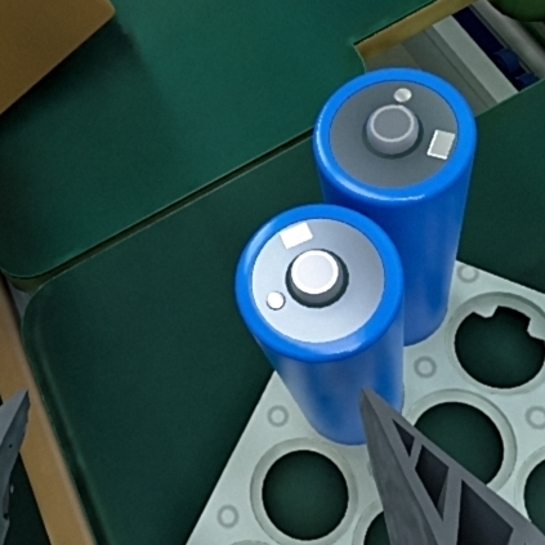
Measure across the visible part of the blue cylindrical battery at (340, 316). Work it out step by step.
Actual size ≈ 3.9 cm
Edges: (270, 361), (403, 277)
Size in pixels = √((403 - 270)² + (361 - 277)²) = 157 px
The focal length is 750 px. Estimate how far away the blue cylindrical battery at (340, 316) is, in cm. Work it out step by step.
Depth = focal length × actual size / size in pixels = 750 × 3.9 / 157 = 18.6 cm
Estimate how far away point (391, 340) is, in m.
0.183
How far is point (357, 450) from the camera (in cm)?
28.5
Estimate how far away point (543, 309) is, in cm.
28.8
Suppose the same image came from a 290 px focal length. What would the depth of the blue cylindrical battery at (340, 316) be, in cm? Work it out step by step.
Depth = focal length × actual size / size in pixels = 290 × 3.9 / 157 = 7.2 cm
